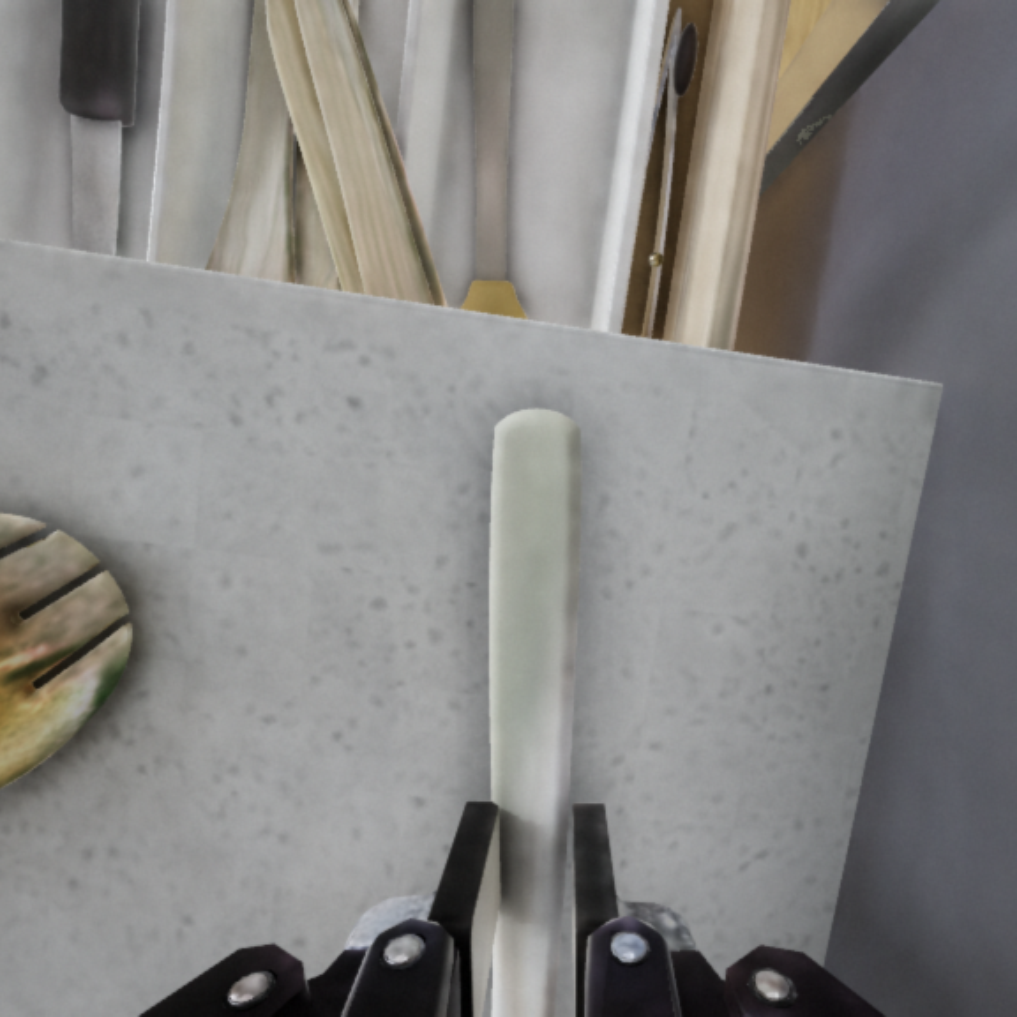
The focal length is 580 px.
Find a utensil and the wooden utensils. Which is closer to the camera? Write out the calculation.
Utensil: at (534, 897), depth ≈ 12.2 cm
Wooden utensils: at (323, 180), depth ≈ 22.9 cm
Comparison: 12.2 < 22.9
Closer: utensil
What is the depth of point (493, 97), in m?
0.269
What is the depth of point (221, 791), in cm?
14.3
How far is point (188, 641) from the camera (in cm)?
13.9
